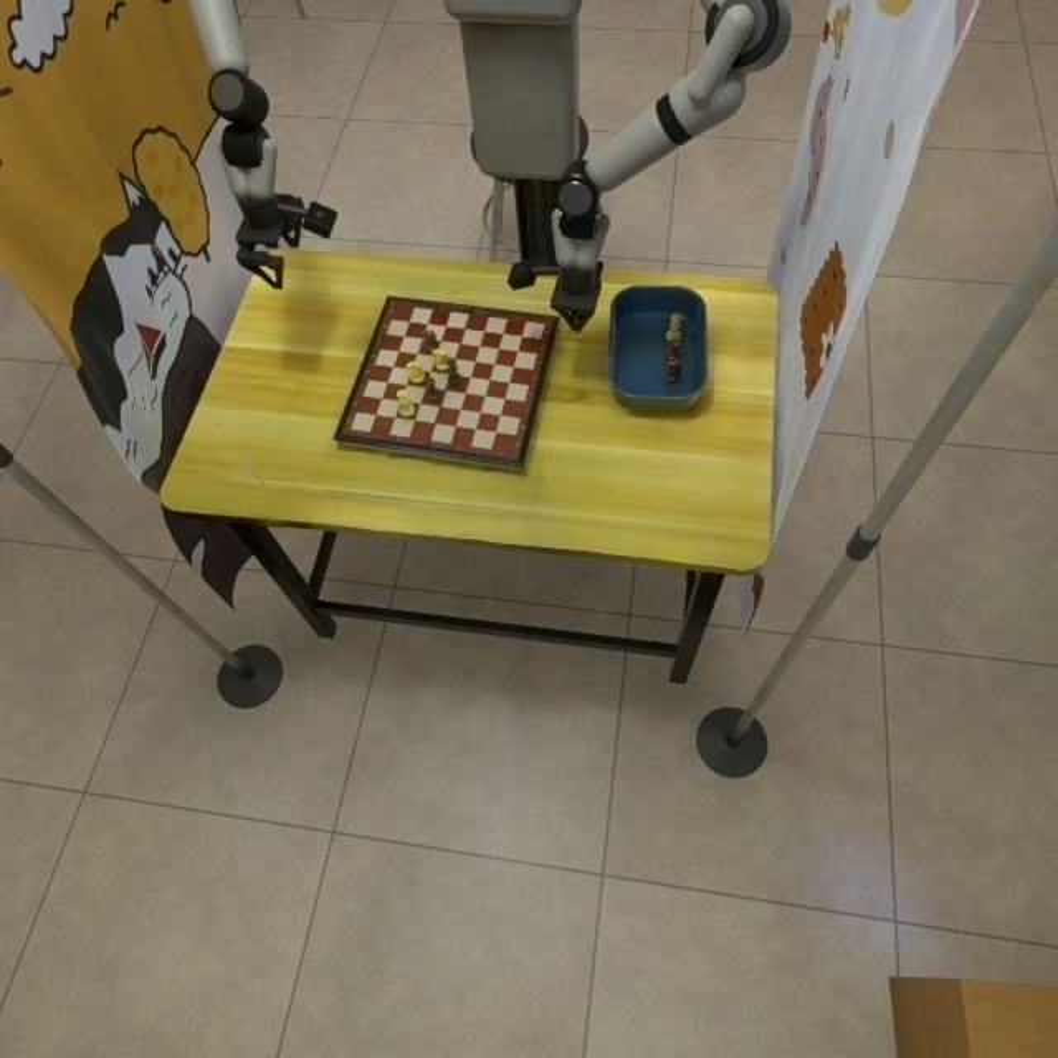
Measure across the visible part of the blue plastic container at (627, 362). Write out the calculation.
Physical span ≈ 16.7 cm
Edge pixels: (608, 347), (707, 347)
Span in pixels = 707 - 608 = 99 px
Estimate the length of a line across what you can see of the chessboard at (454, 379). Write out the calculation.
Physical span ≈ 32.8 cm
Edge pixels: (360, 366), (542, 393)
Span in pixels = √((542 - 360)² + (393 - 366)²) = 184 px
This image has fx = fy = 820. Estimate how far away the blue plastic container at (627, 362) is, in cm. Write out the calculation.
Depth = focal length · physical span / span in pixels = 820 · 16.7 / 99 = 138.3 cm
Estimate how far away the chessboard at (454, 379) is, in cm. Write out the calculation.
Depth = focal length · physical span / span in pixels = 820 · 32.8 / 184 = 146.2 cm
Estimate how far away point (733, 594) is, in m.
2.040
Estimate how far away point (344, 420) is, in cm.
140.1
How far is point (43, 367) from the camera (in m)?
2.520
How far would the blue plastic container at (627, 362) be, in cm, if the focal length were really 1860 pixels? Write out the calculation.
Depth = focal length · physical span / span in pixels = 1860 · 16.7 / 99 = 313.8 cm
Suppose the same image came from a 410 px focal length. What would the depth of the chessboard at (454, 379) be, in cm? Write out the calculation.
Depth = focal length · physical span / span in pixels = 410 · 32.8 / 184 = 73.1 cm
